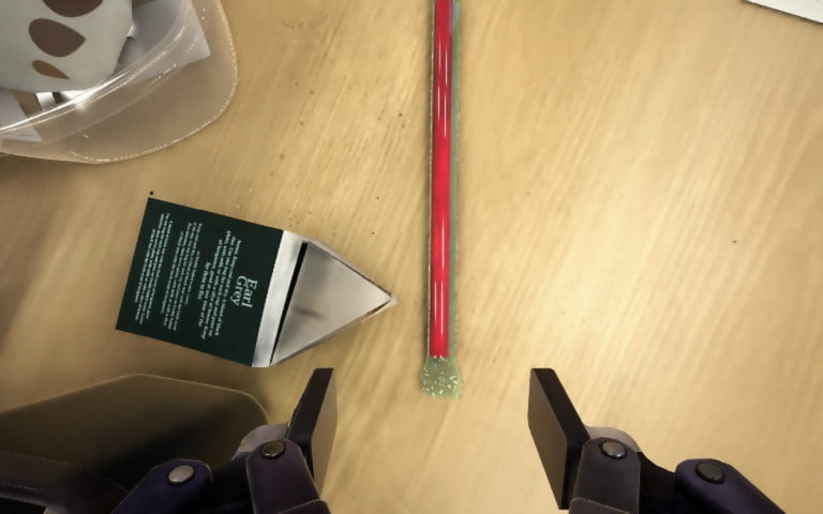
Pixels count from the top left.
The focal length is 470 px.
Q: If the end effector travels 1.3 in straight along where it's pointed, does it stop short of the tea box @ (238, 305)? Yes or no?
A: yes
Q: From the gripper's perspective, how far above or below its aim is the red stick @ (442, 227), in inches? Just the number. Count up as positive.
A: +1.0
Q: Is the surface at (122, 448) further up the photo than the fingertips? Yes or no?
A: no
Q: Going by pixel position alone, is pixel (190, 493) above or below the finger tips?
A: below
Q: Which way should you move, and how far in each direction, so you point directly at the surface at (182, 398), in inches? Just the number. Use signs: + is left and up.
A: (+5.0, -2.0)
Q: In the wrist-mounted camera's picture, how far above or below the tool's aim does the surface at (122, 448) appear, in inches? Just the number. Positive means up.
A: -1.2
